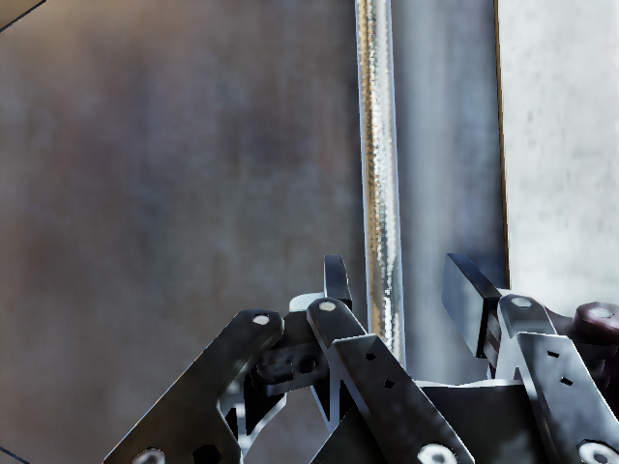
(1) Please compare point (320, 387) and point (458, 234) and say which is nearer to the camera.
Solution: Point (320, 387)
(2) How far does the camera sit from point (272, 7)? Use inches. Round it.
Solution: About 9 inches
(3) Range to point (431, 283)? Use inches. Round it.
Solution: About 7 inches
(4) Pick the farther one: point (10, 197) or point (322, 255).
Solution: Point (10, 197)
